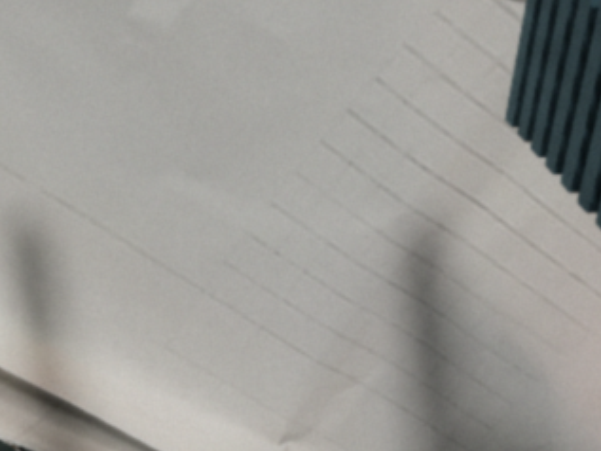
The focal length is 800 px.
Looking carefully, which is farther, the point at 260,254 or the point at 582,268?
the point at 582,268

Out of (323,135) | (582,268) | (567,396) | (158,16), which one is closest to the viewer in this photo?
(158,16)

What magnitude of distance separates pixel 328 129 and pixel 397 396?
3.31 inches

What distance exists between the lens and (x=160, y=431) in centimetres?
21.8

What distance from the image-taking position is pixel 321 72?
0.601ft

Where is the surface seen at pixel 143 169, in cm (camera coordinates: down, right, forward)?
(-1.3, -3.7, 18.6)

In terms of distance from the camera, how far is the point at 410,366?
0.230 metres

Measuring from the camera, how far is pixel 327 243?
0.677 feet

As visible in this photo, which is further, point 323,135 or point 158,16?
point 323,135

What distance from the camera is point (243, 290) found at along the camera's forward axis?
0.679ft

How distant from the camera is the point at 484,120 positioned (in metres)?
0.196

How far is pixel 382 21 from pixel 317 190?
0.145 ft

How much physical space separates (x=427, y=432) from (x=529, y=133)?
0.156 m

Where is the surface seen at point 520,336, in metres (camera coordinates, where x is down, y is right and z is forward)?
(0.030, 0.060, 0.232)

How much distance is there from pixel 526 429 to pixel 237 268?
0.343 ft

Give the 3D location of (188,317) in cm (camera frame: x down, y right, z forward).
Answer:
(2.3, -2.9, 20.6)

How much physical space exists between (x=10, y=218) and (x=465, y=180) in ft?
0.365

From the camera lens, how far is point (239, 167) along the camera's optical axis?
19.1 cm

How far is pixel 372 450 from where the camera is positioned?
0.785ft

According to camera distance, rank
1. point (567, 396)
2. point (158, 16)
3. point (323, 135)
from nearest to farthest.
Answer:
point (158, 16) < point (323, 135) < point (567, 396)

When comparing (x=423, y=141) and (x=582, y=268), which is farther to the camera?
(x=582, y=268)

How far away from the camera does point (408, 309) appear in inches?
8.71
